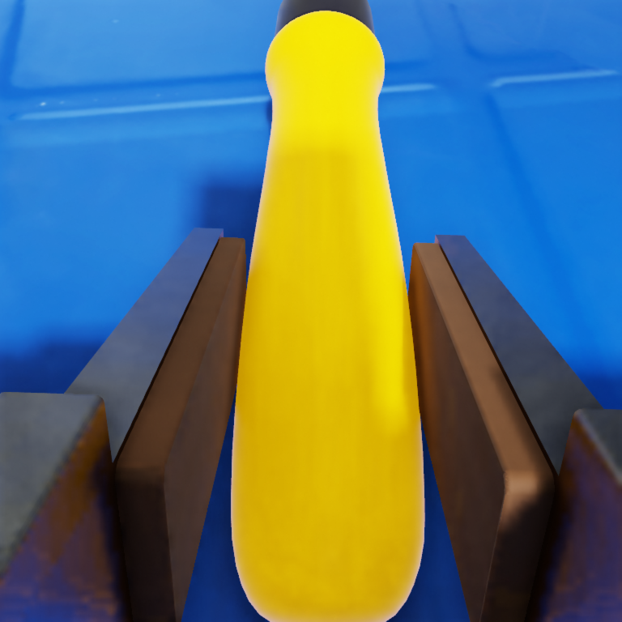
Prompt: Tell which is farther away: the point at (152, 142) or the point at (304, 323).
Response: the point at (152, 142)

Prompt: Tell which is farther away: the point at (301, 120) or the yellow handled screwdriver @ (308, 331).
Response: the point at (301, 120)

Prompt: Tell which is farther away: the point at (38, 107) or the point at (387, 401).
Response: the point at (38, 107)

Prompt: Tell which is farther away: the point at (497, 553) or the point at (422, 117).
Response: the point at (422, 117)

